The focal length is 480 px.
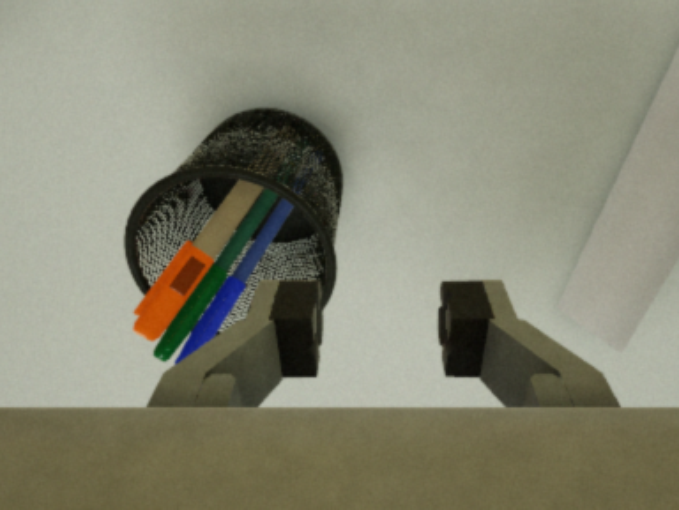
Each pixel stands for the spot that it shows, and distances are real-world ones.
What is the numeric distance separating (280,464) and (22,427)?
1.52 inches

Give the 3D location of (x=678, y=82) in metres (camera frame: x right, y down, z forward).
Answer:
(0.177, -0.090, 0.237)

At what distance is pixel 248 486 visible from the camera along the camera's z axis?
6.2 cm

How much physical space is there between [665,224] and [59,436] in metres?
0.29

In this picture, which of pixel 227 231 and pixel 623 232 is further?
pixel 623 232

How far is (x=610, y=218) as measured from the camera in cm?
28.1

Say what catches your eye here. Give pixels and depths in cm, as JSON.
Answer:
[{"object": "highlighter", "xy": [204, 245], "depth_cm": 22.7}, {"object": "blue pen", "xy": [218, 305], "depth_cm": 22.7}, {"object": "green pen", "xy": [174, 340], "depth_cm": 21.2}, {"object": "white tent name card", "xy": [630, 248], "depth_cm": 27.5}]

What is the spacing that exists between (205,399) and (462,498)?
4.6 cm

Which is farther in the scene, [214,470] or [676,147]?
[676,147]

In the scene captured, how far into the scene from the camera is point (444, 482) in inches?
2.37

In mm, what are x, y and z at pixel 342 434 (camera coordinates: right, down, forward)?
(0, 25, 67)

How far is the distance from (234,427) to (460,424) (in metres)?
0.03

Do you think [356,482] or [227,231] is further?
[227,231]

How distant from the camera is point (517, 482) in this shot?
0.06 meters

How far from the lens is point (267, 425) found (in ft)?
0.23

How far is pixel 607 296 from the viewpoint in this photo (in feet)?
0.96

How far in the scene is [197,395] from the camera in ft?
0.28

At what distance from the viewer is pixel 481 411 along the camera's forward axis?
0.231ft
